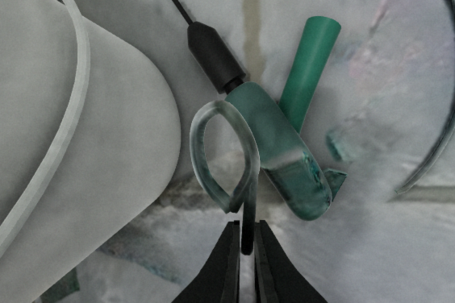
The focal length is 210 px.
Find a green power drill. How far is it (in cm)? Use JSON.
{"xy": [284, 127], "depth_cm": 21.2}
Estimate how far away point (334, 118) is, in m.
0.250
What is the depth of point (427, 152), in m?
0.239
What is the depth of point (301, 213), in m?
0.218
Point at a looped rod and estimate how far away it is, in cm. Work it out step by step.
Location: (248, 195)
Edge pixels: (202, 187), (259, 168)
Size in the image = √((259 - 202)² + (187 - 168)²) = 60 px
Physical size ≈ 2.7 cm
Distance = focal length · physical size / size in the image = 210 · 2.7 / 60 = 9.4 cm
